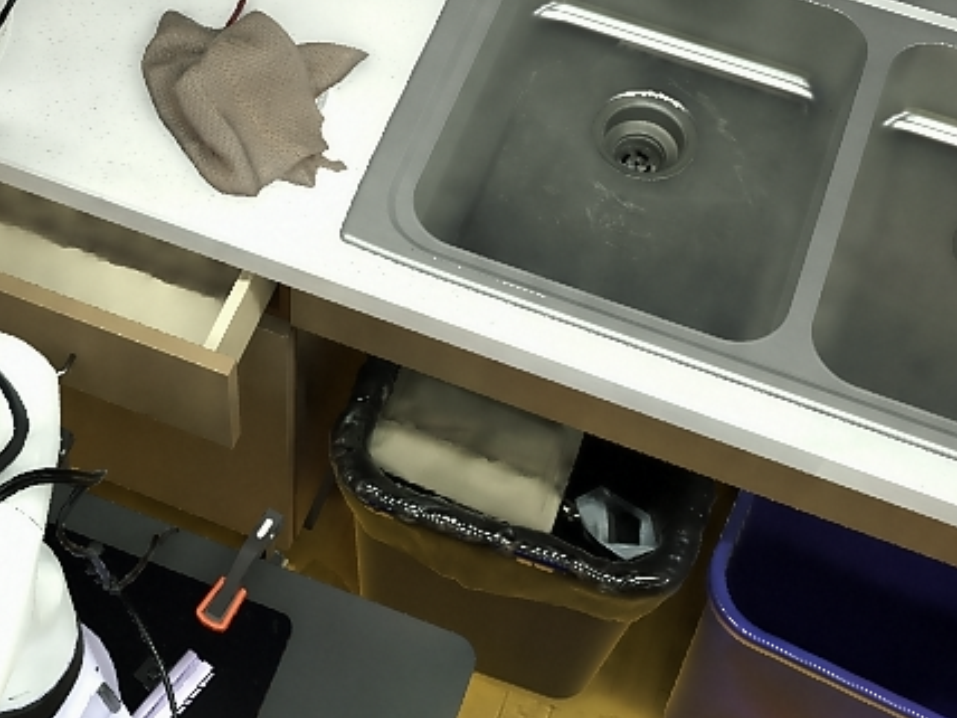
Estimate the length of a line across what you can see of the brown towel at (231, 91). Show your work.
Actual size ≈ 19.4 cm
Endpoints: (145, 50), (324, 137)
Size in pixels = √((324 − 145)² + (137 − 50)²) = 199 px
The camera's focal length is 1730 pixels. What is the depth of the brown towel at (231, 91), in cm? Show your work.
Depth = focal length × actual size / size in pixels = 1730 × 19.4 / 199 = 168.7 cm
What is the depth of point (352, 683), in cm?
140.3
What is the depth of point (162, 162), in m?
1.635
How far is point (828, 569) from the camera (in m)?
2.097
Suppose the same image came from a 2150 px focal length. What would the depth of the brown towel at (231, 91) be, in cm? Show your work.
Depth = focal length × actual size / size in pixels = 2150 × 19.4 / 199 = 209.6 cm
